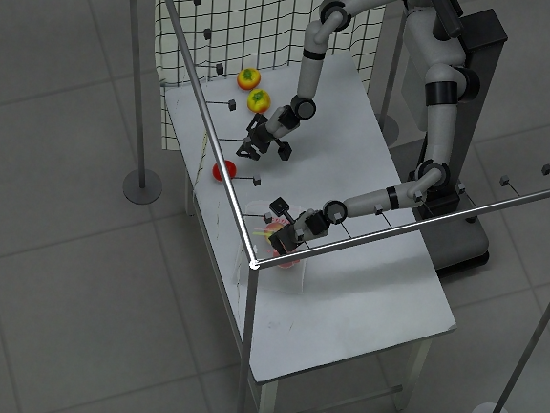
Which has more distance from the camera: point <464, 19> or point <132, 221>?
point <132, 221>
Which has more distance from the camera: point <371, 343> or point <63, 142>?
point <63, 142>
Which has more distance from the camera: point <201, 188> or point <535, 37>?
point <535, 37>
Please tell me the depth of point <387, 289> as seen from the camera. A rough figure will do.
15 feet
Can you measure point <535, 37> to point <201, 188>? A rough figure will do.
6 feet
